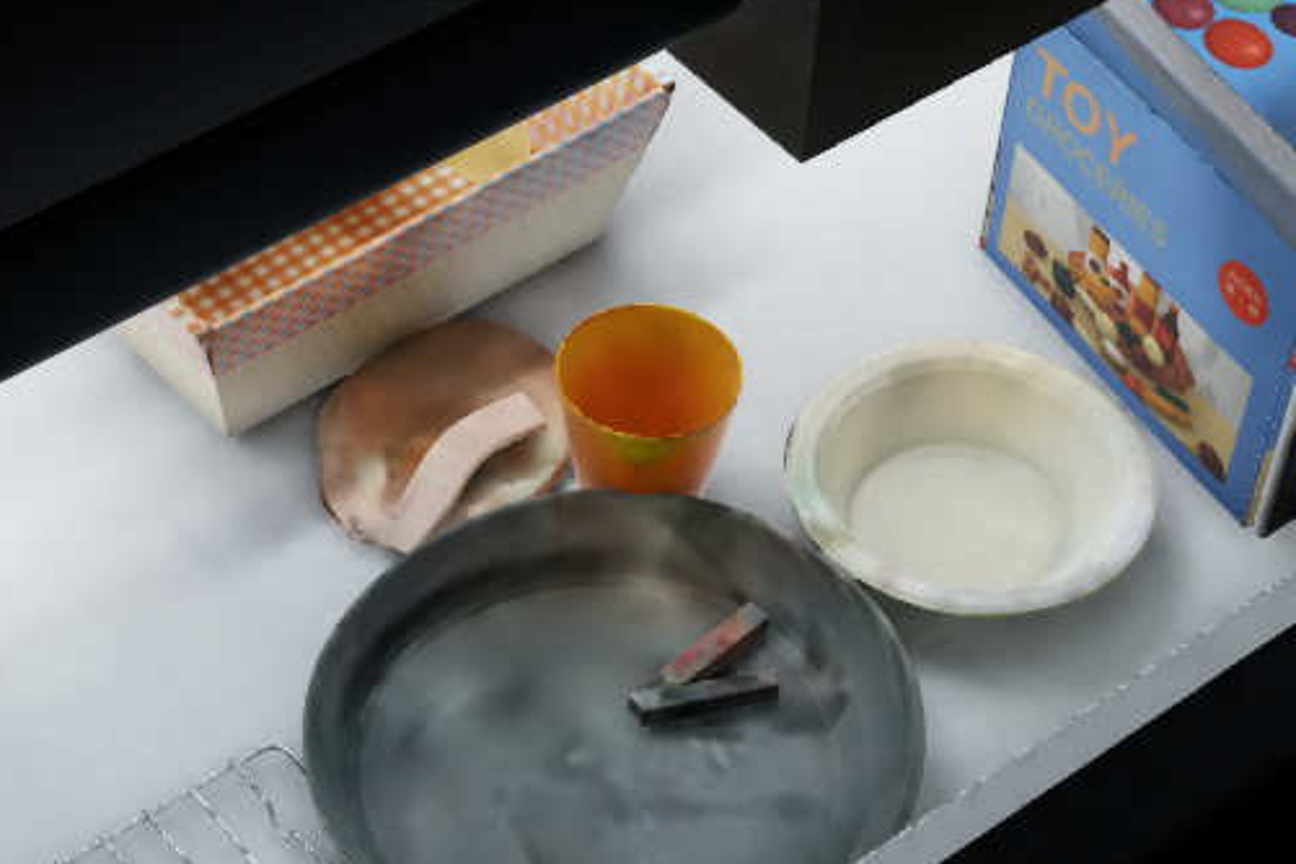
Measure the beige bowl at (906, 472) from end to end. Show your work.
Actual span ~ 15.8 cm
Opposite edges: (783, 478), (1155, 478)
Apparent span = 1155 - 783 = 372 px
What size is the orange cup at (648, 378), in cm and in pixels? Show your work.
Actual span ~ 8.4 cm
Opposite edges: (639, 494), (654, 305)
Apparent span = sqrt((654 - 639)**2 + (494 - 305)**2) = 190 px
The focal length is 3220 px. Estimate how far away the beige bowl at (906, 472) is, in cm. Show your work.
Depth = focal length * actual span / apparent span = 3220 * 15.8 / 372 = 136.8 cm
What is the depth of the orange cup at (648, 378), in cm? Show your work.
Depth = focal length * actual span / apparent span = 3220 * 8.4 / 190 = 142.4 cm
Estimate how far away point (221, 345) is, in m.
1.35
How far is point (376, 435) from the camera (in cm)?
141.5
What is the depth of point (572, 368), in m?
1.38
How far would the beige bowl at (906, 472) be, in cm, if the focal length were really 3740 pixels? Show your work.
Depth = focal length * actual span / apparent span = 3740 * 15.8 / 372 = 158.8 cm
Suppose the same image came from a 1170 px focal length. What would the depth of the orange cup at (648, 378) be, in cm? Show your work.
Depth = focal length * actual span / apparent span = 1170 * 8.4 / 190 = 51.7 cm
